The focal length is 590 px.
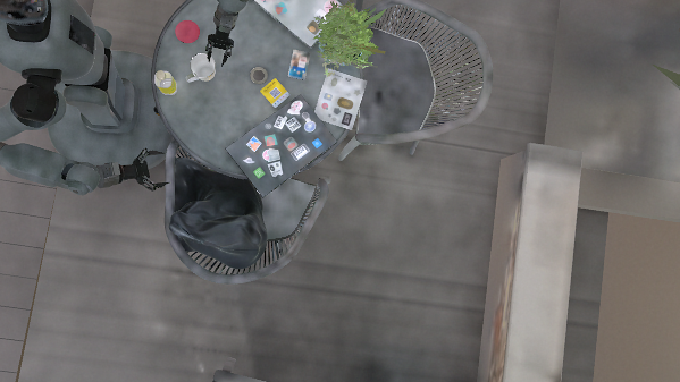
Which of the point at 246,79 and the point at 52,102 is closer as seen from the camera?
the point at 52,102

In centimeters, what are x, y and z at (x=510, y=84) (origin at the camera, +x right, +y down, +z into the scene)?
(93.5, -58.6, 318.6)

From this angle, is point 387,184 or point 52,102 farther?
point 387,184

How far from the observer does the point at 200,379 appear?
9.510 ft

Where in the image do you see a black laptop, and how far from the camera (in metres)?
(299,139), 2.271 metres

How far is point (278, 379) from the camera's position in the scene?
9.627 feet

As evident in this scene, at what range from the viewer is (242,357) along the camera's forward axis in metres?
2.926

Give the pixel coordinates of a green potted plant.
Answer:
(343, 31)

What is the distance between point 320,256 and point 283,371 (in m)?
0.597

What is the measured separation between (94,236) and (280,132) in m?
1.249

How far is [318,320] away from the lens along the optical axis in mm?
2978

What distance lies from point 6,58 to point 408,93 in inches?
63.92

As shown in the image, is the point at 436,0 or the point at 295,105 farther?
the point at 436,0

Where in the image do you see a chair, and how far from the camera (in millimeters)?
(411,76), 2696 millimeters

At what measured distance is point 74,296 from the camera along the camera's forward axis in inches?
113.22

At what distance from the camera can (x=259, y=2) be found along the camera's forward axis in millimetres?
2310

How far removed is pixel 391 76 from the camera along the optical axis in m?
2.687

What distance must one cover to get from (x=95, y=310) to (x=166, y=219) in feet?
3.196

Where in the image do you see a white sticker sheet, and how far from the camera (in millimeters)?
(341, 107), 2326 millimeters

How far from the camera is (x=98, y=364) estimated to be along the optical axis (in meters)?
2.860

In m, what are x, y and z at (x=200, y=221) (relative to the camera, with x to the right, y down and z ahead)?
(-0.511, 0.112, 2.163)
